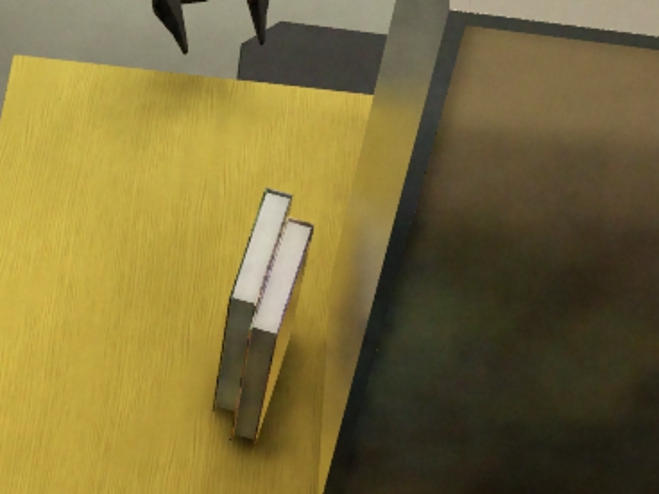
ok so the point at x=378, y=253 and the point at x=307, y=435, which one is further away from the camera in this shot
The point at x=307, y=435.
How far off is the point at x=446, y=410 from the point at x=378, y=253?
24 centimetres.
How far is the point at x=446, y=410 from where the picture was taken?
206 centimetres.
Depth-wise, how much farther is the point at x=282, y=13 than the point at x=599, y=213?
202 centimetres.
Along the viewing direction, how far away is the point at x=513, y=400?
204 centimetres.
